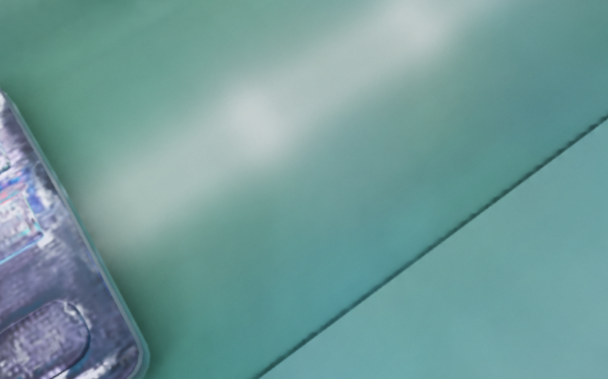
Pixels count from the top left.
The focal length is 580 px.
Input: how much further is the spot at pixel (348, 122) than the spot at pixel (528, 328) from the cam
(in centimeters) Reply in plain English.
Output: That's about 3.9cm.
Input: How much farther from the viewer is the spot at pixel (388, 14) than the spot at pixel (573, 340) (centimeters)? Reply in plain English.
Output: Roughly 5.8cm farther from the camera.
Input: Is the camera more than 9.7cm away from the spot at pixel (275, 107)? (Y/N)
Output: Y
Input: Calculate the distance from the spot at pixel (573, 340) to the spot at pixel (388, 14). (in centimeters) Reply in plain English.
Output: Approximately 12.7cm.
Input: I'd like the distance from the camera to the spot at pixel (309, 252). (in centimeters) Reply in plain English.
Output: Somewhere near 17.8cm.
